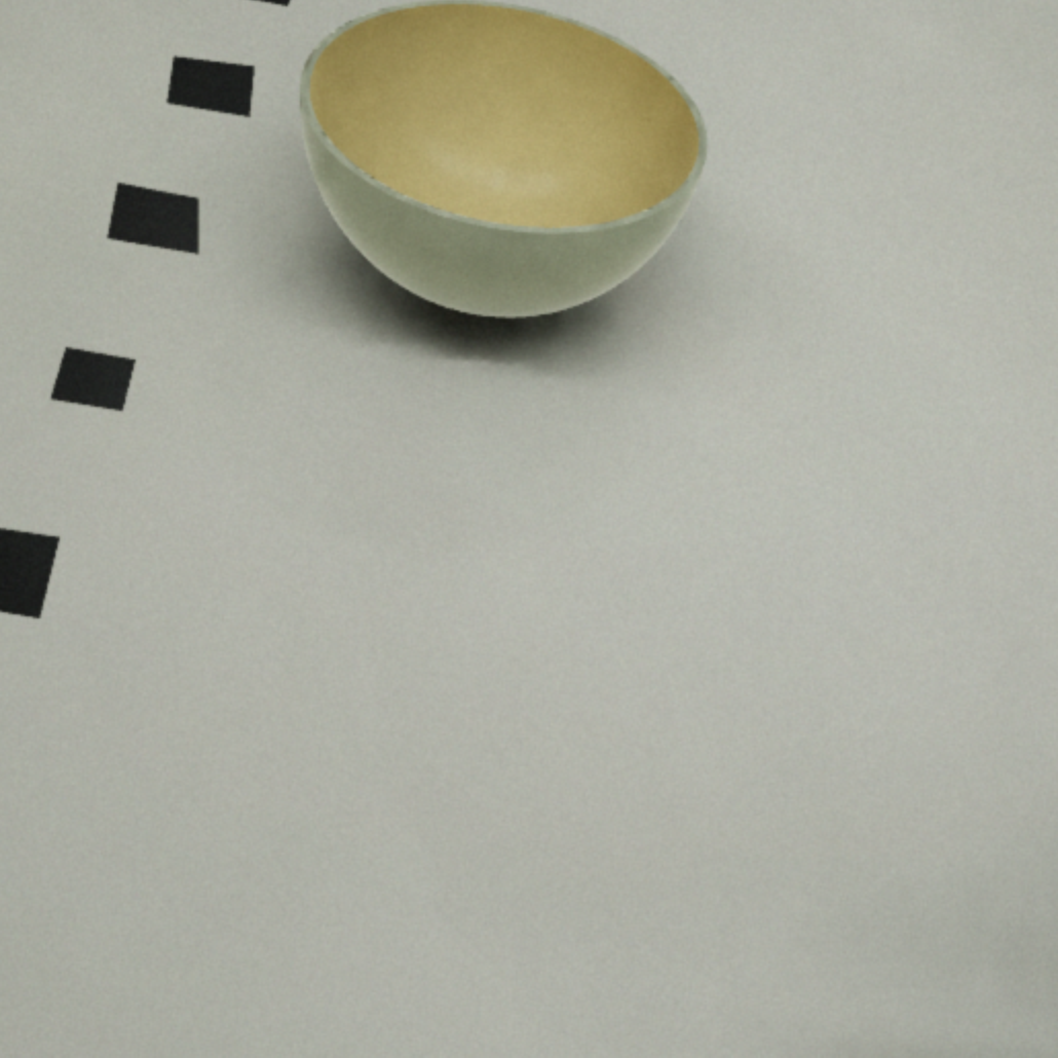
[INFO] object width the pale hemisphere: 3.1 inches.
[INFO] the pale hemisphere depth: 15.1 inches.
